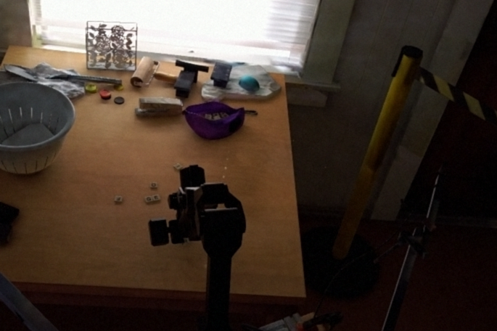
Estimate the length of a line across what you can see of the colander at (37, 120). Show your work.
Actual span ≈ 24.3 cm
Endpoints: (37, 82), (37, 172)
Span in the image = 172 - 82 = 90 px
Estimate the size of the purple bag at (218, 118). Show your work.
Actual span ≈ 17.5 cm
Endpoints: (189, 125), (245, 113)
Span in the image = sqrt((245 - 189)^2 + (125 - 113)^2) = 57 px
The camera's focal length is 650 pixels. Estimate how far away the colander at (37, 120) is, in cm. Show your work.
Distance from the camera = focal length * actual span / span in the image = 650 * 24.3 / 90 = 175.5 cm
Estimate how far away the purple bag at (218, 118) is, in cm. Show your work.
Distance from the camera = focal length * actual span / span in the image = 650 * 17.5 / 57 = 199.6 cm
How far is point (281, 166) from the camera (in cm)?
189.4
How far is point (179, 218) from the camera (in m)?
1.531
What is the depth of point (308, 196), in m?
2.734
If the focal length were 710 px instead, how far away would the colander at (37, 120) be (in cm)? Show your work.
Distance from the camera = focal length * actual span / span in the image = 710 * 24.3 / 90 = 191.7 cm
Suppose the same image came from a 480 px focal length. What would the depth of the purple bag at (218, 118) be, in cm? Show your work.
Distance from the camera = focal length * actual span / span in the image = 480 * 17.5 / 57 = 147.4 cm
